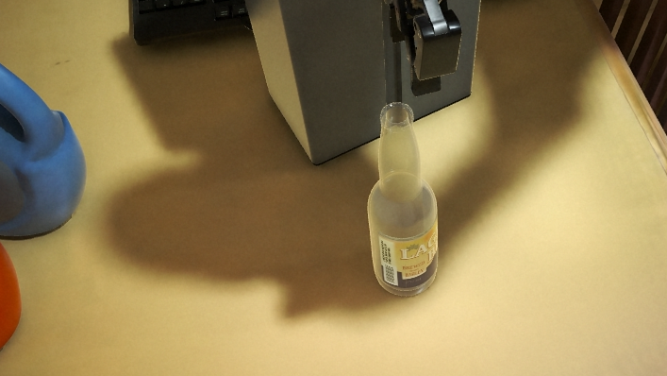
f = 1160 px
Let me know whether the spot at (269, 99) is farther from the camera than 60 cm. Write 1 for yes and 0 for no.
1
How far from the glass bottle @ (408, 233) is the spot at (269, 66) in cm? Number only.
26.6
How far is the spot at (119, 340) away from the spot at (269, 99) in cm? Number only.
31.3
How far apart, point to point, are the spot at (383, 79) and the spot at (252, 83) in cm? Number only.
19.0
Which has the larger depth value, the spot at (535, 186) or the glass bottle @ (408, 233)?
spot at (535, 186)
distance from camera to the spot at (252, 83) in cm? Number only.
125.9
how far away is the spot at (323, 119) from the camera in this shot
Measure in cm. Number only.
112.9
